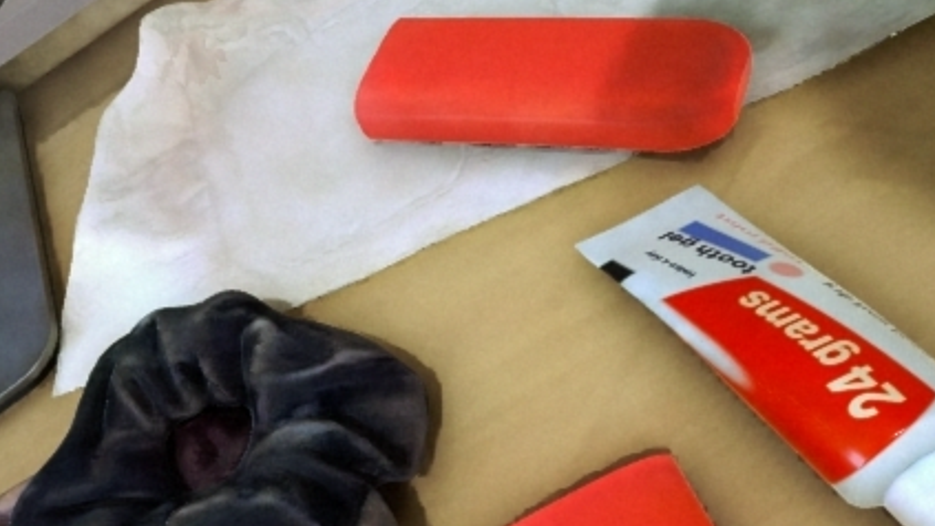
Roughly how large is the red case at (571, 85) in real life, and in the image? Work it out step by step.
Physical size: about 10.7 cm
Endpoints: (358, 85), (747, 85)
Size in the image = 747 - 358 = 389 px
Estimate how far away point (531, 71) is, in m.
0.18
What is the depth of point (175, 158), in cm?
24.6
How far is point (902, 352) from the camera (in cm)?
10.9
